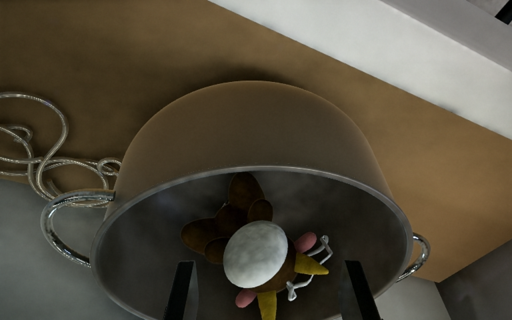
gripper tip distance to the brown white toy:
1.5 centimeters
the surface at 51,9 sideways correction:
7.5 centimeters left
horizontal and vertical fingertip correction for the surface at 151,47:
4.4 centimeters left / 8.0 centimeters up
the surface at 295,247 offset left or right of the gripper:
1.4 centimeters right
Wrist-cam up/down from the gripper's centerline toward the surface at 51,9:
Up
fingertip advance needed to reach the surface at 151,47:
3.2 centimeters
